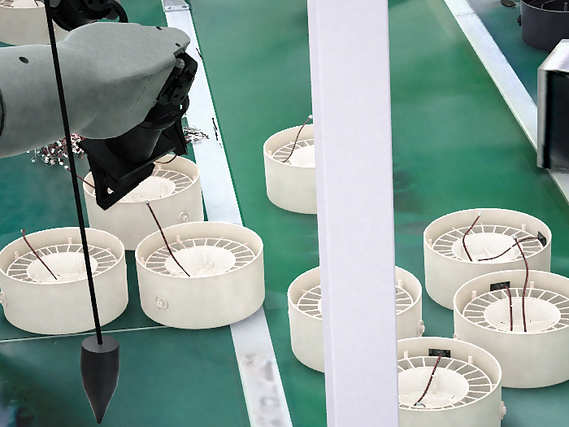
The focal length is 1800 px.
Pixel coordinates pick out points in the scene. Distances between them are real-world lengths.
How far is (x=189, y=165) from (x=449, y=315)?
416 millimetres

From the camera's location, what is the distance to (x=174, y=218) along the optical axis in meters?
2.131

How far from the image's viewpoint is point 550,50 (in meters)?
2.687

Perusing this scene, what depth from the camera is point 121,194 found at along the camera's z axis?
2076 mm

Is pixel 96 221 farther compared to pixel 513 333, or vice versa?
pixel 96 221

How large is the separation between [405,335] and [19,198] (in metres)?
0.647

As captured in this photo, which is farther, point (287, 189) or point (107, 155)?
point (287, 189)

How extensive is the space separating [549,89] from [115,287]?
63.2 centimetres

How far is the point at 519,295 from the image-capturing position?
1.920 meters

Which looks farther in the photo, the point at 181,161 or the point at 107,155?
the point at 181,161

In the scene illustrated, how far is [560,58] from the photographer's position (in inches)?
89.49

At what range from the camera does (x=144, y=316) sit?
1988 mm

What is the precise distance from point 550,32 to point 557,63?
1.413 feet

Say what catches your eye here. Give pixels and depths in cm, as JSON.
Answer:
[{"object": "white housing", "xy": [543, 311], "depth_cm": 189.2}]

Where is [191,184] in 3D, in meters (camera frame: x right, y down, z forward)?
(-0.110, -0.035, 2.141)

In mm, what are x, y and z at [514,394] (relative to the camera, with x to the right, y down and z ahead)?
(231, 181, 1813)

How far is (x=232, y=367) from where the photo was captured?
1.879 m

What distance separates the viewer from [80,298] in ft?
6.374
